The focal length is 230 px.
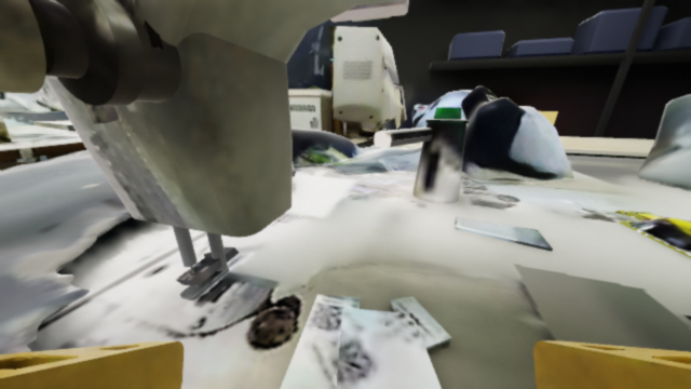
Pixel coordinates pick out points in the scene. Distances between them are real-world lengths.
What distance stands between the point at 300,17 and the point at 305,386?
160mm

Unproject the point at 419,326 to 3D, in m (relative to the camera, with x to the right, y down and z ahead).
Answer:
(0.042, 0.074, 0.127)

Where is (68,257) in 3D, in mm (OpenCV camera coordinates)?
(-179, 41, 147)

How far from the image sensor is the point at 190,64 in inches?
2.78

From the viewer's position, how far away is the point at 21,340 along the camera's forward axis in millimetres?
96

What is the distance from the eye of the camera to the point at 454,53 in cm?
150.2

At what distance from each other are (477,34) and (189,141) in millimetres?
1906

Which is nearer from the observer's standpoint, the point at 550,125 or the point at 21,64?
the point at 21,64

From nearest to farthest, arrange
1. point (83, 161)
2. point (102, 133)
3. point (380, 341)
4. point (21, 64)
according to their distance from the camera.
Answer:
point (21, 64)
point (102, 133)
point (380, 341)
point (83, 161)

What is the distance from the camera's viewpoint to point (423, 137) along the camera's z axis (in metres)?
0.282

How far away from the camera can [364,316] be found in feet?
0.431

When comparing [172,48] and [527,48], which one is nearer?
[172,48]

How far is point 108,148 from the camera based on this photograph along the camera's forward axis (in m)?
0.096

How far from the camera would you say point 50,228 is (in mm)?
191

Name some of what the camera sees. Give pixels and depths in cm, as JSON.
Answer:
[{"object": "green capped gray spool", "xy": [444, 160], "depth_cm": 29.3}, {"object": "pale flat rectangular strip", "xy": [539, 241], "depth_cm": 21.5}]

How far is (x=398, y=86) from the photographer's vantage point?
91.9 cm

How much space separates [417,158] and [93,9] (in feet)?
1.584
